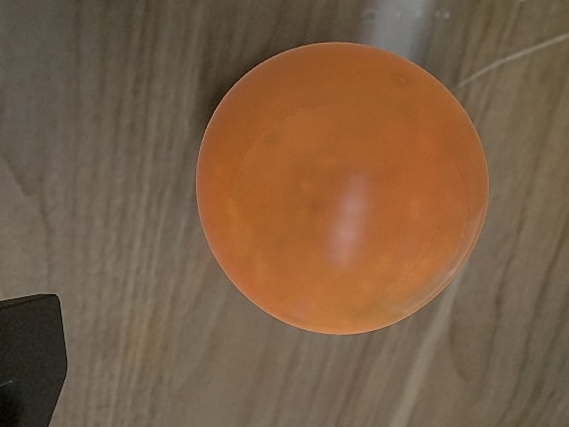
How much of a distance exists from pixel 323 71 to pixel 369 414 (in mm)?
153

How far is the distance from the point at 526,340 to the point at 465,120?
0.118 metres

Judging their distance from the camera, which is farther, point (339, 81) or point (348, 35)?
point (348, 35)

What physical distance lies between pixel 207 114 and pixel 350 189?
83 millimetres

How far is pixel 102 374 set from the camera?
211mm

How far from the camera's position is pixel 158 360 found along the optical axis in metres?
0.209

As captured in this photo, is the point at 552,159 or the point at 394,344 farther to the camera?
the point at 394,344

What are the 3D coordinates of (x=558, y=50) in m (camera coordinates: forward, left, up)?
(0.170, -0.088, 0.053)

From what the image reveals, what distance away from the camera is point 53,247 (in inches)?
7.61

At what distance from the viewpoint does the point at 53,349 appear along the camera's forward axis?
8.2 cm

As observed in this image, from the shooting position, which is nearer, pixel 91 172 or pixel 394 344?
pixel 91 172

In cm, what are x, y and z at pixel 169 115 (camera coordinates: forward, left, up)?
(17.7, 3.9, 3.3)

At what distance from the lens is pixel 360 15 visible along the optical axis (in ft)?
0.546

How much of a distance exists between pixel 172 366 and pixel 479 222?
0.135 meters

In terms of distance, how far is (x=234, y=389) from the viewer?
21.4cm

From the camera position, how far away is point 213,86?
174mm

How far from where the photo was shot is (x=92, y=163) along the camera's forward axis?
7.19 inches
